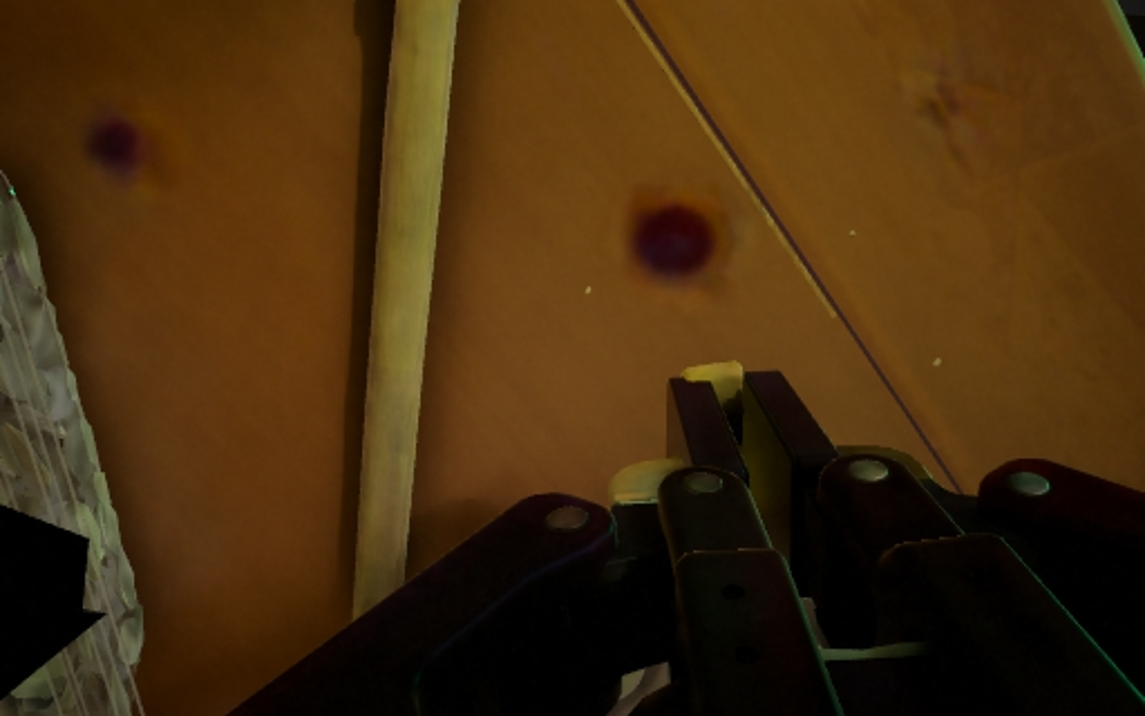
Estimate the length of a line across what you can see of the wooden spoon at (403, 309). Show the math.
Actual span ≈ 1.2 cm
Opposite edges: (372, 306), (429, 312)
Apparent span = √((429 − 372)² + (312 − 306)²) = 57 px
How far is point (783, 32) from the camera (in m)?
0.21
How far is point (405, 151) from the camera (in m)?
0.20
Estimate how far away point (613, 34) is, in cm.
20.5
